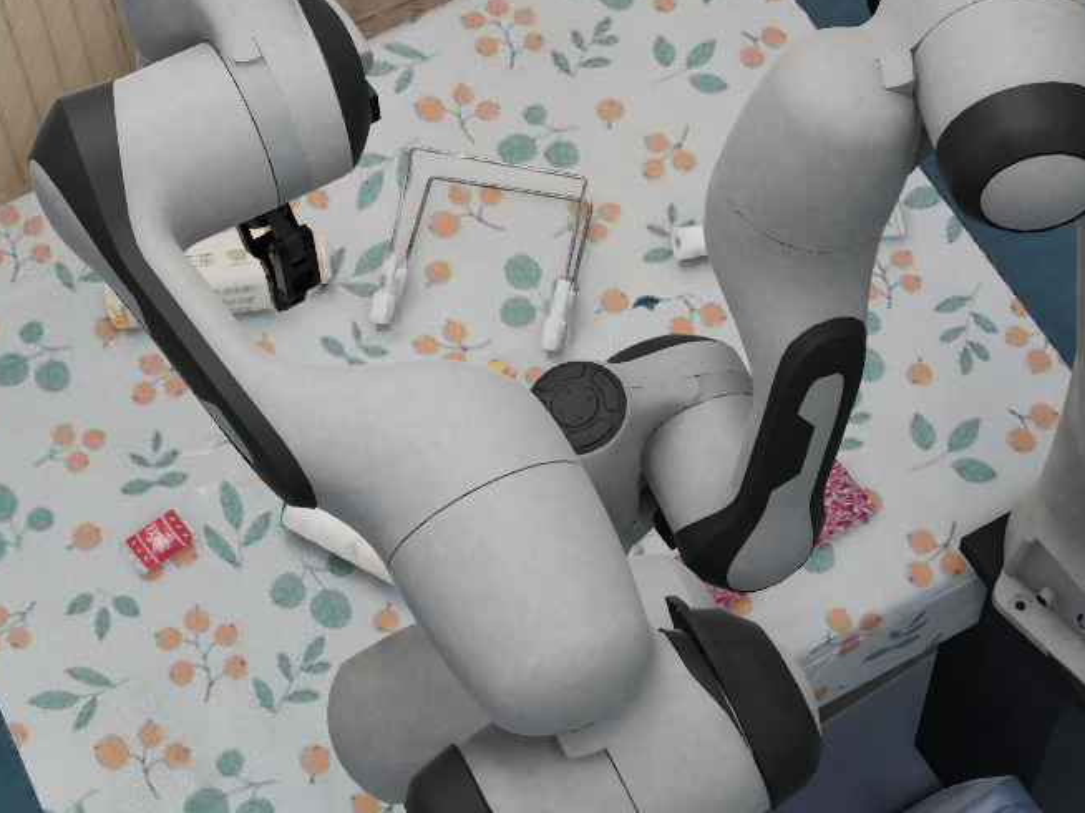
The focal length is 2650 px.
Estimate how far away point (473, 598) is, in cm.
125.7
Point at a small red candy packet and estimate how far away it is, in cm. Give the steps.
Location: (180, 531)
Opposite edges: (131, 559), (187, 521)
Size in the image = √((187 - 131)² + (559 - 521)²) = 68 px
True size ≈ 5.5 cm
Distance from the camera = focal length · true size / size in the image = 2650 · 5.5 / 68 = 214.3 cm
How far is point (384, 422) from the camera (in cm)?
129.1
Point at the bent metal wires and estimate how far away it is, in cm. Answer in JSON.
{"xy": [568, 299], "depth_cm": 220.9}
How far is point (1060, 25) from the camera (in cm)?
148.0
